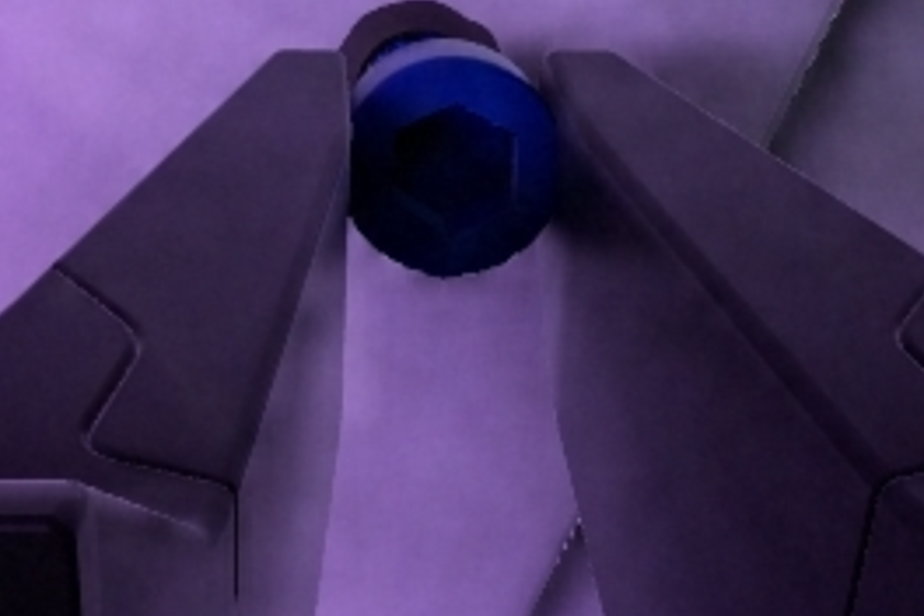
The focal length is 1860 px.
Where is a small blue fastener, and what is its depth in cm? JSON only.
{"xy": [488, 159], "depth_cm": 10.8}
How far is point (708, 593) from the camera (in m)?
0.080
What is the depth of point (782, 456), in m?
0.070
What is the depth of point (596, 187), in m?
0.093
